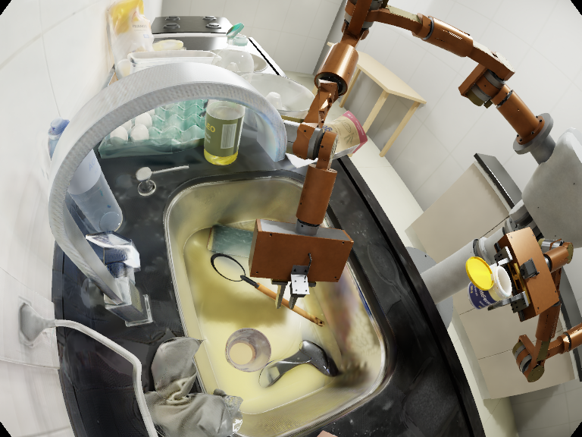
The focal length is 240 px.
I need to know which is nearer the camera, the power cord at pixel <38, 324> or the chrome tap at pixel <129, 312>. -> The power cord.
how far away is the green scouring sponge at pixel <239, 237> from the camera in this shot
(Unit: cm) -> 56.4 cm.
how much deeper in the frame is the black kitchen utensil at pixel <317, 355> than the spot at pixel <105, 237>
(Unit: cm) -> 24.1 cm.
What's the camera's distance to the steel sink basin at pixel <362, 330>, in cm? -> 42.3 cm.
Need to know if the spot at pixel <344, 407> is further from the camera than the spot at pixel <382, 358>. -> No.
